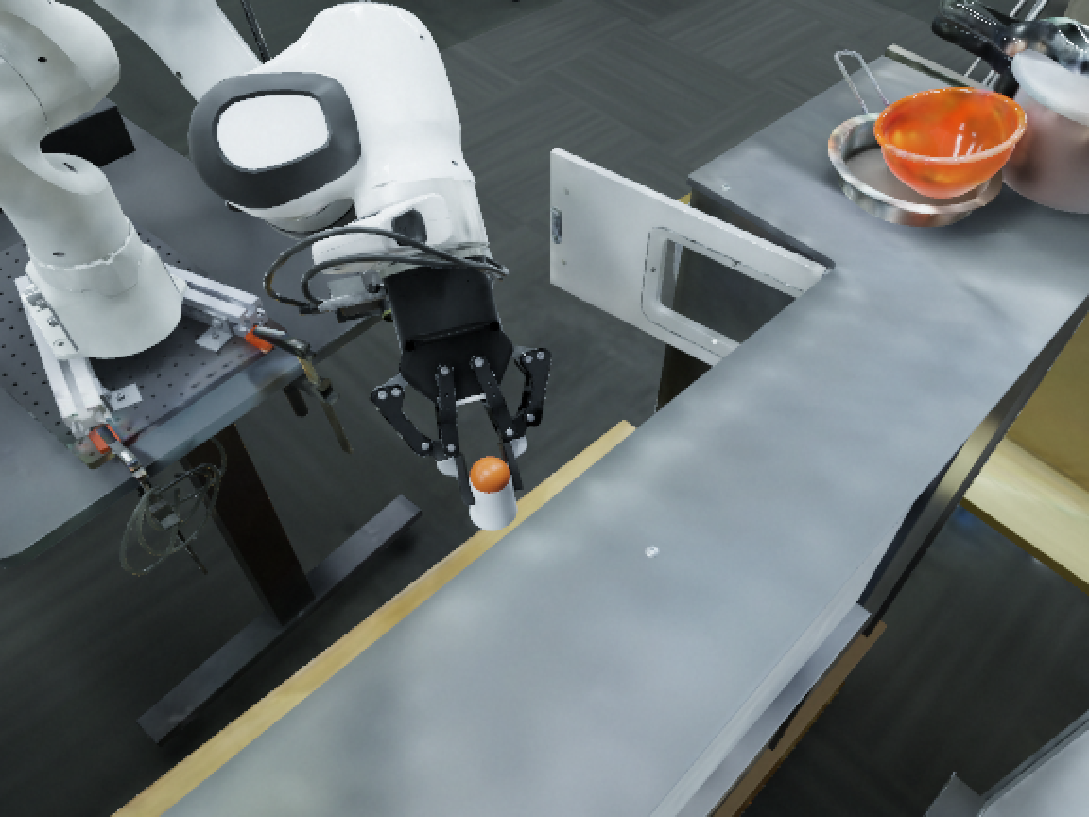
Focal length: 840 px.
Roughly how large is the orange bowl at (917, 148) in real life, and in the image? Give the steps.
Physical size ~ 10.6 cm
Opposite edges: (887, 163), (1024, 110)
Size in the image = sqrt((1024 - 887)**2 + (163 - 110)**2) = 147 px
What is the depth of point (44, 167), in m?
0.905
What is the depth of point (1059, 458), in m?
1.180
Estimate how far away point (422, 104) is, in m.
0.571
